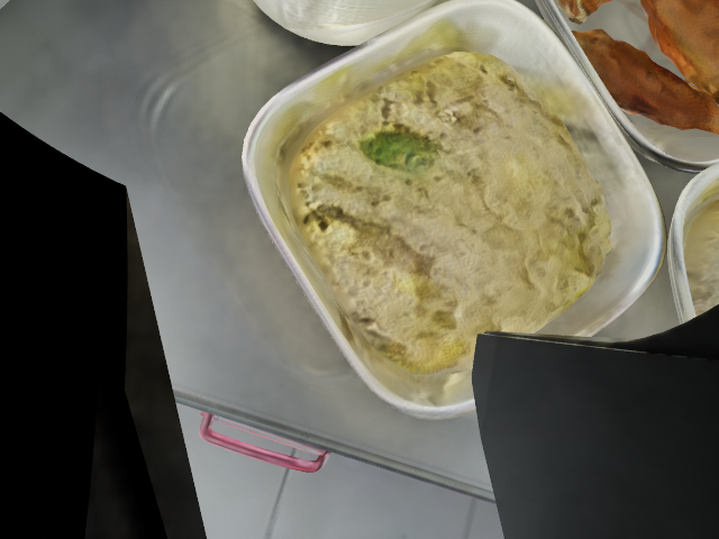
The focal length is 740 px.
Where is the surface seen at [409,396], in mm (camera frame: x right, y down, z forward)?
(19, 50, 288)

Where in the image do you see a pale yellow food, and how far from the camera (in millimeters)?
(402,190), 286 millimeters

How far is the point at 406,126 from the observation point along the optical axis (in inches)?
11.63

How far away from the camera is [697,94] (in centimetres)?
32.8

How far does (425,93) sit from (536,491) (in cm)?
23.3

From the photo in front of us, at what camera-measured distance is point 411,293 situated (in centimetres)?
28.6

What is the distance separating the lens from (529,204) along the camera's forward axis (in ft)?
0.953

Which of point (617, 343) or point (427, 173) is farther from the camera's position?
point (427, 173)

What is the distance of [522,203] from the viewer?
0.289 m

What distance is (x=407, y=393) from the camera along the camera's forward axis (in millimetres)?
291

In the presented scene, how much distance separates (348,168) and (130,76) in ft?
0.393

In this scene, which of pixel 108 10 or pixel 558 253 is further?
pixel 108 10

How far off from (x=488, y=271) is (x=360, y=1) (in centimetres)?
11.6

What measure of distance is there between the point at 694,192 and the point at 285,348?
0.610 ft

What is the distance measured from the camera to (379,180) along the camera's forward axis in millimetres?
285

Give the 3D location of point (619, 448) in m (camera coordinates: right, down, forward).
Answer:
(0.023, 0.016, 0.065)

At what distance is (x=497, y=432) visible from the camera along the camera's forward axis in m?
0.113

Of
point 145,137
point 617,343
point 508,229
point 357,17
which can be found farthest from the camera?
point 145,137
